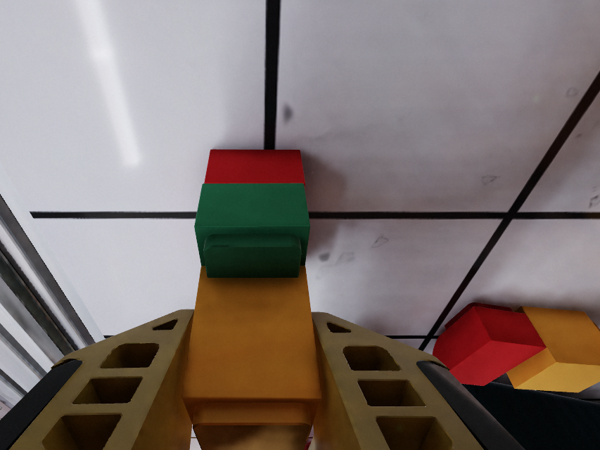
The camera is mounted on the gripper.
To center on the long red toy brick near [223, 159], the arm must translate left.
The long red toy brick near [223, 159] appears at a camera distance of five inches.
